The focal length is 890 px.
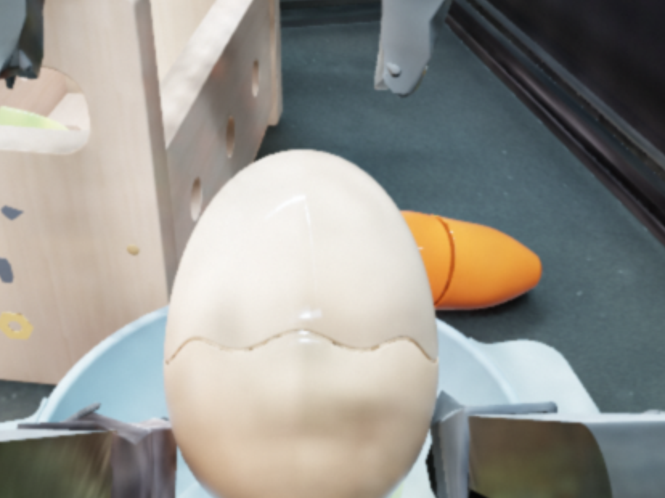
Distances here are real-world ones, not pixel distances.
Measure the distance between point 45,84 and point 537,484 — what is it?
38.7 cm

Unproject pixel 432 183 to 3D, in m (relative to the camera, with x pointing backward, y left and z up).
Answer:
(-0.404, -0.046, 0.030)

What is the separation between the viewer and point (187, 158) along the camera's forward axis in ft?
0.939

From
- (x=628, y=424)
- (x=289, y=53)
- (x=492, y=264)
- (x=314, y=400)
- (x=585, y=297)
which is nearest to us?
(x=628, y=424)

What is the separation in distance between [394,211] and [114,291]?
6.01 inches

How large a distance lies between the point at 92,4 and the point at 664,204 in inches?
9.74

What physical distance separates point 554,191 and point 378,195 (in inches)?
11.09

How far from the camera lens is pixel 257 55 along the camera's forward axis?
39.1cm

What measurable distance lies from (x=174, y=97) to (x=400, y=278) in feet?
0.598

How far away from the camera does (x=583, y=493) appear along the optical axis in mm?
70

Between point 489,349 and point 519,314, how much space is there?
97 mm

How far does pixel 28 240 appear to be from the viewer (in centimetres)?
26.0

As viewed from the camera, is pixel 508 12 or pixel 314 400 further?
pixel 508 12

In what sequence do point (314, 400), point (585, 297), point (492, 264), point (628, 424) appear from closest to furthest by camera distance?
point (628, 424) → point (314, 400) → point (492, 264) → point (585, 297)

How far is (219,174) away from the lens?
0.334m

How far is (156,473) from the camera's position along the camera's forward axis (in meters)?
0.132

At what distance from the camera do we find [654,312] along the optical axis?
0.331m

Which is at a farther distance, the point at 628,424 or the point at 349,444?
the point at 349,444

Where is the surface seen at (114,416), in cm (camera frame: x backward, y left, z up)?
(-24.4, 5.9, -4.6)

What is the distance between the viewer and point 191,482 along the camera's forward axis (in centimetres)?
25.8

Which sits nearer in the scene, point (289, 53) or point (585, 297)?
point (585, 297)

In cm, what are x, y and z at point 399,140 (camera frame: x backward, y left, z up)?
(-43.7, -3.3, 5.3)

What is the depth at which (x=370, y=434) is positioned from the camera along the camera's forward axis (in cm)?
12.0
